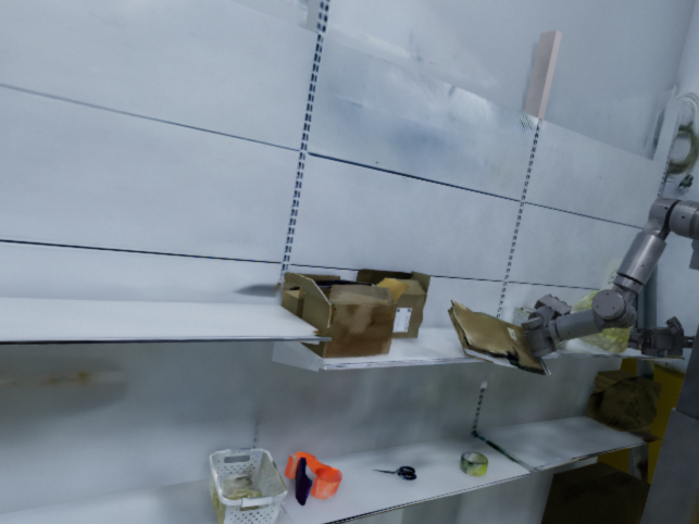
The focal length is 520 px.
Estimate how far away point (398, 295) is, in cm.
136.9
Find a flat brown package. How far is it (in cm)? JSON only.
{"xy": [501, 334], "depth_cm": 164.0}
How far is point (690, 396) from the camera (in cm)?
162.4
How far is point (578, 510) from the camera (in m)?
2.27
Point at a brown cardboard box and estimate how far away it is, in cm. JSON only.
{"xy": [356, 320], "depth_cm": 128.8}
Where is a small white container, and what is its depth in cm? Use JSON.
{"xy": [221, 514], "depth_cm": 121.8}
